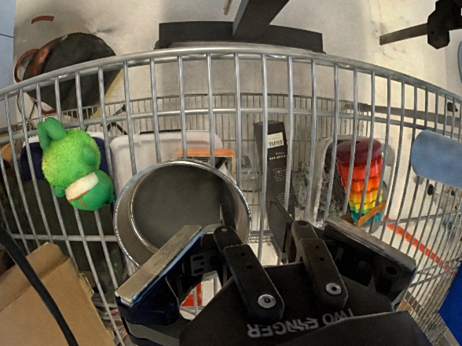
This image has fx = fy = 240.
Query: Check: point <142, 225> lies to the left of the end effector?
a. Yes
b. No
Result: a
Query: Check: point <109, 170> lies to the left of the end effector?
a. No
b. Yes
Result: b
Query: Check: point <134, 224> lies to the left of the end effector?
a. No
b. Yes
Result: b
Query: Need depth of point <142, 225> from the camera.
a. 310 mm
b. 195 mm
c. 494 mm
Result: b
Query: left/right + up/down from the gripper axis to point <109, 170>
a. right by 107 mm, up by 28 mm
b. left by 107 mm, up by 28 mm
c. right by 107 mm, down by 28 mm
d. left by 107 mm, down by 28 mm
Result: b
